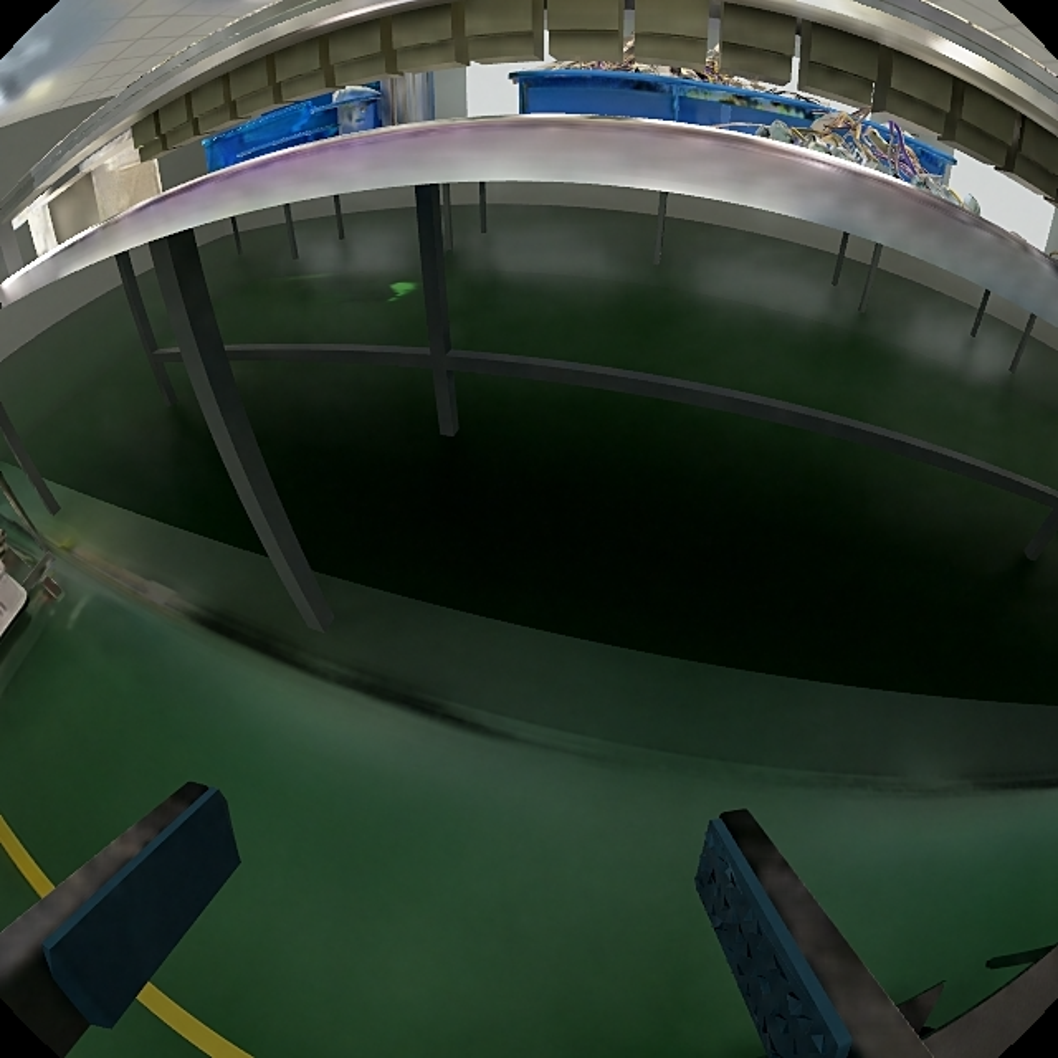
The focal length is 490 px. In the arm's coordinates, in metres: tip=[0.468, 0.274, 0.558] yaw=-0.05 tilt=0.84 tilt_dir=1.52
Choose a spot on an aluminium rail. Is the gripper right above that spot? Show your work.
Aluminium rail: pixel (339, 14)
Where the gripper would land: (518, 908)
Offset right in the image ≈ -0.101 m
Offset up in the image ≈ 0.325 m
Image right, in the arm's axes = (cos(yaw), sin(yaw)) = (cos(-0.05), sin(-0.05)) = (0.999, -0.050)
Image up, in the arm's axes = (-sin(yaw), cos(yaw)) = (0.050, 0.999)
Move = offset right × image right + offset up × image up = -0.101 × (0.999, -0.050) + 0.325 × (0.050, 0.999) = (-0.085, 0.330) m
Goal = tip + move = (0.468, 0.274) + (-0.085, 0.330) = (0.383, 0.604) m
Distance to move = √((-0.085)² + 0.330²) = 0.341 m
Lined up (within 0.02 m)? 0.341 ≥ 0.02, so no
